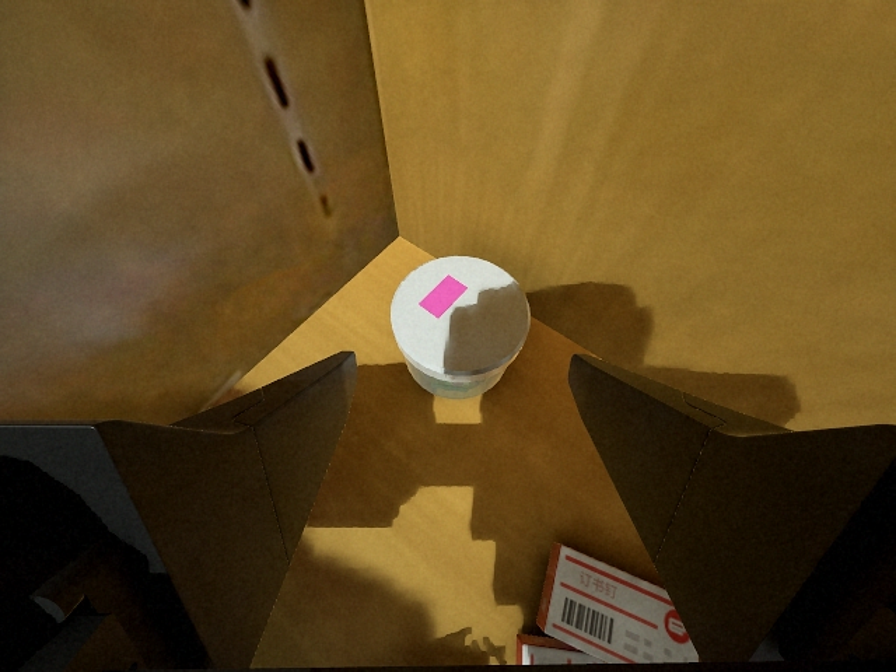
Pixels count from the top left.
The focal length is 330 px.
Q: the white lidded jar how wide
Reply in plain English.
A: I'd estimate 5.8 cm.
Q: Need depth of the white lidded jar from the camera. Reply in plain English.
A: The depth is 13.1 cm.
